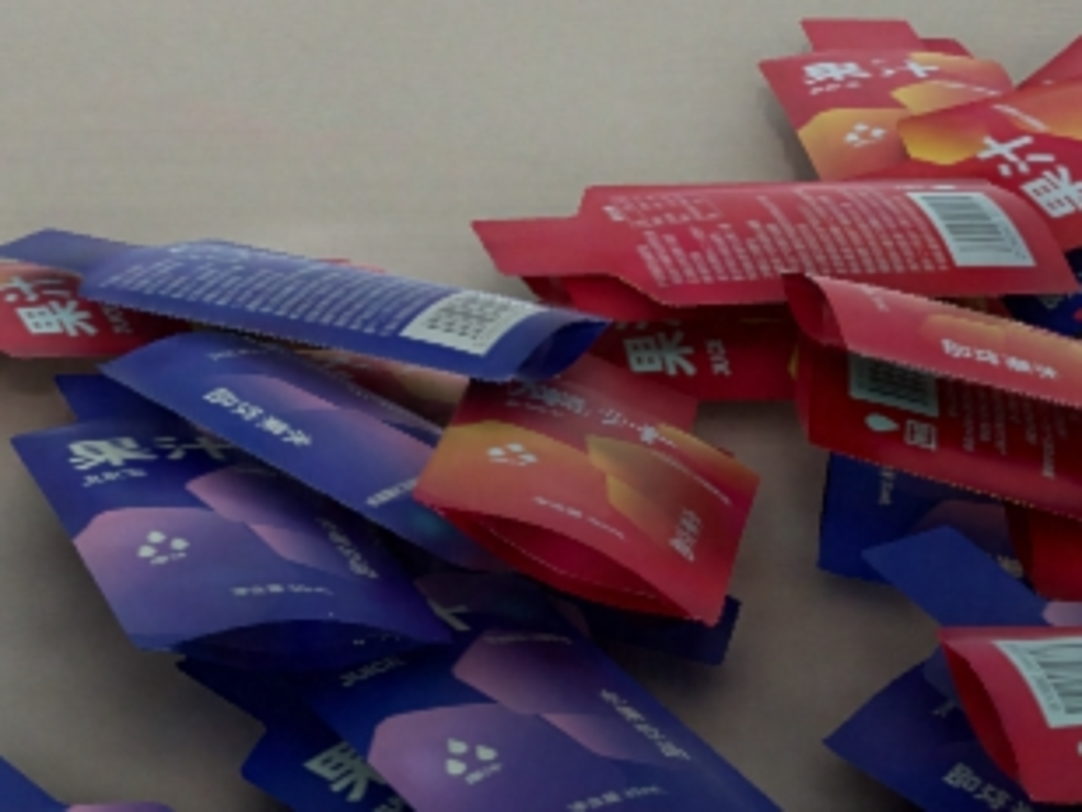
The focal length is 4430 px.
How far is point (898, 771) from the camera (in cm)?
86.8
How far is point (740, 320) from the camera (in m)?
1.04
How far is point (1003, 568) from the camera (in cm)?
91.3
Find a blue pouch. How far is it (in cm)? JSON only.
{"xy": [302, 313], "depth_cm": 95.5}
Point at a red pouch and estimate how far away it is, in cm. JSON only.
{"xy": [681, 236], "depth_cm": 102.6}
